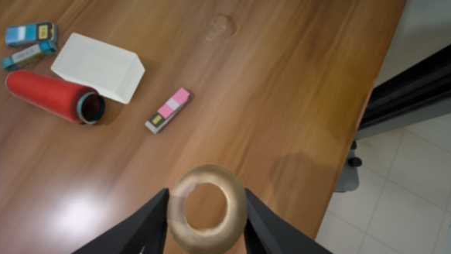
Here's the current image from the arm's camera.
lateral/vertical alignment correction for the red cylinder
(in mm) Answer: left 185, then up 26
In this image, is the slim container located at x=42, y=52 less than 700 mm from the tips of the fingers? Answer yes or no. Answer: Yes
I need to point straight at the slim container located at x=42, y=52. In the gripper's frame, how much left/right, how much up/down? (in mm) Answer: left 247, then up 68
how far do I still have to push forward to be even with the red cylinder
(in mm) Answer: 143
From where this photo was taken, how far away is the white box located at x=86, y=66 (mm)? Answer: 251
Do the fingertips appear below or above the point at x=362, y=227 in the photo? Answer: Above
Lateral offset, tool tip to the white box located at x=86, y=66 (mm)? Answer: left 158
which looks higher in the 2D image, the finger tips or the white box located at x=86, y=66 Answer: The white box located at x=86, y=66
